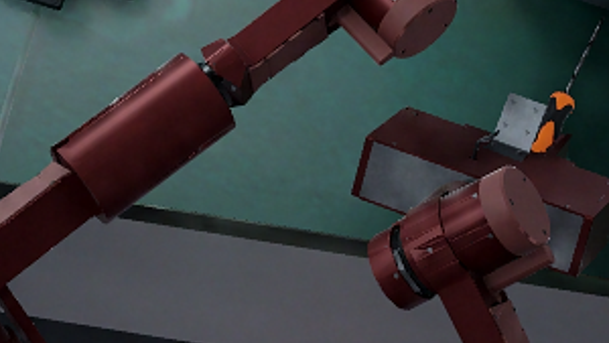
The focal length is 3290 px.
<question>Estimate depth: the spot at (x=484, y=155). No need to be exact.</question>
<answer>approximately 7 feet</answer>
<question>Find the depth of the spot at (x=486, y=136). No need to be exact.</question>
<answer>approximately 7 feet</answer>
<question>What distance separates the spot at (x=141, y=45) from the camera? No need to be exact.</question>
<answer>approximately 8 feet</answer>
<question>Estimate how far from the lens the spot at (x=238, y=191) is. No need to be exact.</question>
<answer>approximately 8 feet</answer>
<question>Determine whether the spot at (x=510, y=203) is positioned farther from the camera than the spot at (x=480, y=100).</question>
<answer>no</answer>
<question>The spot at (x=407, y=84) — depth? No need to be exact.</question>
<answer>approximately 8 feet</answer>
